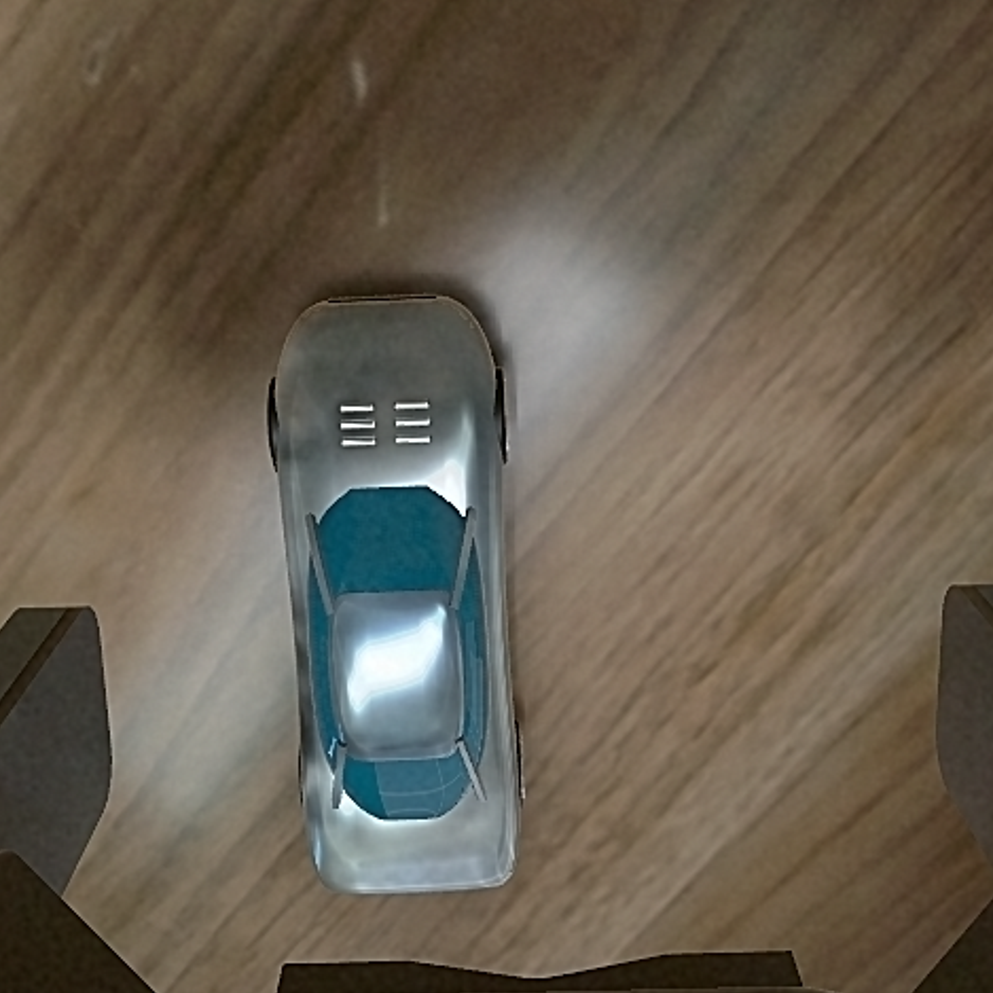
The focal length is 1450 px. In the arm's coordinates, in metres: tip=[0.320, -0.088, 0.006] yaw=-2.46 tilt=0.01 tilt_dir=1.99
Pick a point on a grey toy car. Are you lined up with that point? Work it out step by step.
Grey toy car: pixel (401, 553)
Where the gripper would land: (514, 480)
Offset right in the picture: about -0.016 m
Offset up in the picture: about -0.004 m
Picture right, in the arm's axes = (cos(yaw), sin(yaw)) = (cos(-2.46), sin(-2.46)) = (-0.777, -0.630)
Picture up, in the arm's axes = (-sin(yaw), cos(yaw)) = (0.630, -0.777)
Move = offset right * picture right + offset up * picture up = -0.016 * (-0.777, -0.630) + (-0.004) * (0.630, -0.777) = (0.010, 0.013) m
New position = tip + move = (0.320, -0.088) + (0.010, 0.013) = (0.330, -0.075) m
Distance to move = sqrt(0.010^2 + 0.013^2) = 0.016 m
Lined up (within 0.02 m)? 0.016 < 0.02, so yes
